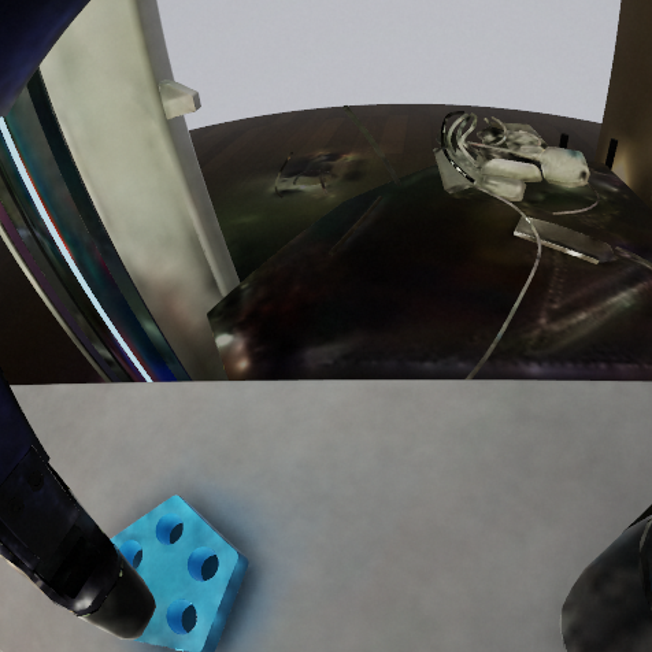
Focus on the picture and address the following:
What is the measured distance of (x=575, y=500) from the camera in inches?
4.23

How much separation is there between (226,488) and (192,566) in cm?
3.3

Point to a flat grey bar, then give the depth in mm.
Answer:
[574,244], 470 mm

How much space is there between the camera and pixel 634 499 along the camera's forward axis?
0.10 m

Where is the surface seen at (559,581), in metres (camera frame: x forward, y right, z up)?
(0.089, 0.068, -0.075)

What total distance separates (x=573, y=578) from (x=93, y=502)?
0.589 ft

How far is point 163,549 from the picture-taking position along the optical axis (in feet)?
0.36

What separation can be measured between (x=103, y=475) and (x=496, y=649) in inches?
6.31

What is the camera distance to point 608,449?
4.64 inches

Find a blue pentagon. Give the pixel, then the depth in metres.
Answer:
(180, 573), 0.103 metres

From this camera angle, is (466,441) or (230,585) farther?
(466,441)

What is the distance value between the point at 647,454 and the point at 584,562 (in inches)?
2.10

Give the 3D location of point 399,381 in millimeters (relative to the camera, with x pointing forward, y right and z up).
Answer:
(159, 29, -22)

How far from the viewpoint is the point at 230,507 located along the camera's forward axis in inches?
5.10

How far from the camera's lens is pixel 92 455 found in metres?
0.16

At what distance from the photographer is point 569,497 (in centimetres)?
10.9

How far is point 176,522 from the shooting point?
0.12m

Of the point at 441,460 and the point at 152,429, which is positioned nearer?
the point at 441,460

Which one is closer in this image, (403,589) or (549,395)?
(403,589)
